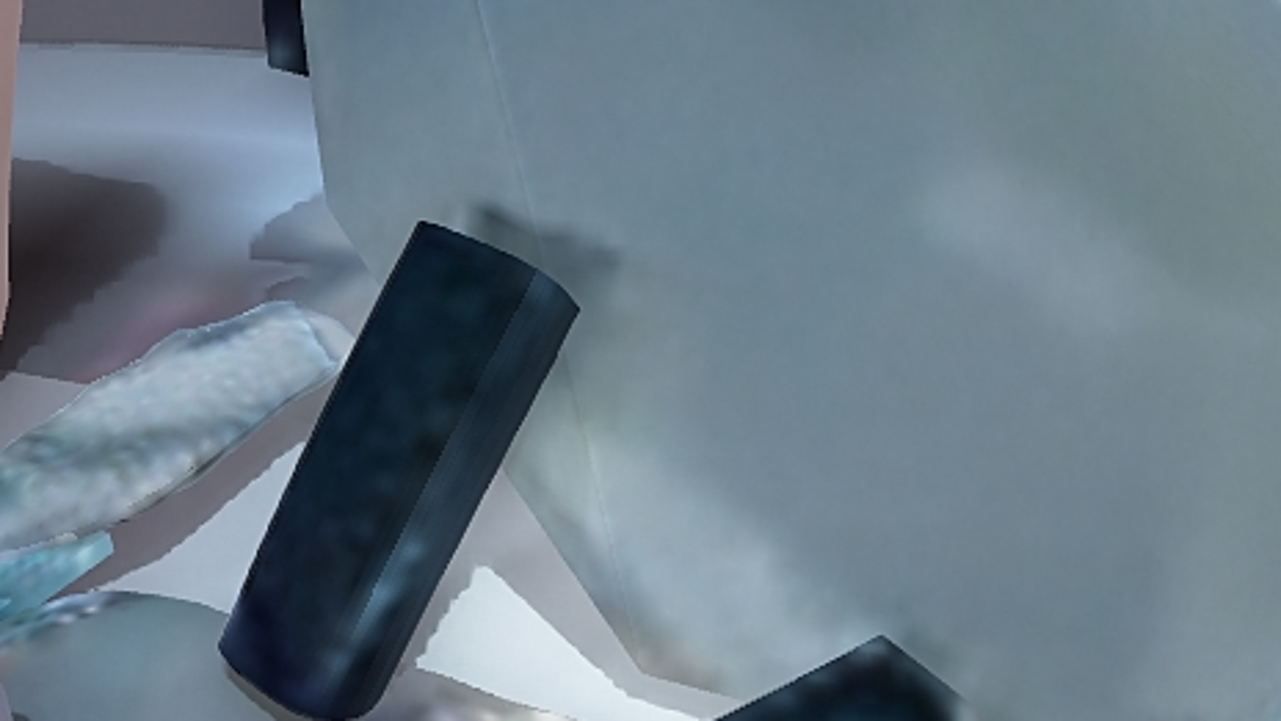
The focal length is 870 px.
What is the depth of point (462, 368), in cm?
8.4
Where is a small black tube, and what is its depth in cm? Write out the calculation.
Pixel: (379, 465)
Endpoints: (295, 466), (455, 549)
Apparent size = sqrt((455 - 295)^2 + (549 - 466)^2) = 180 px
Physical size: about 1.9 cm
Depth = focal length * physical size / apparent size = 870 * 1.9 / 180 = 9.2 cm
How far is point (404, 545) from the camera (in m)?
0.09
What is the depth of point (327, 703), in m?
0.09
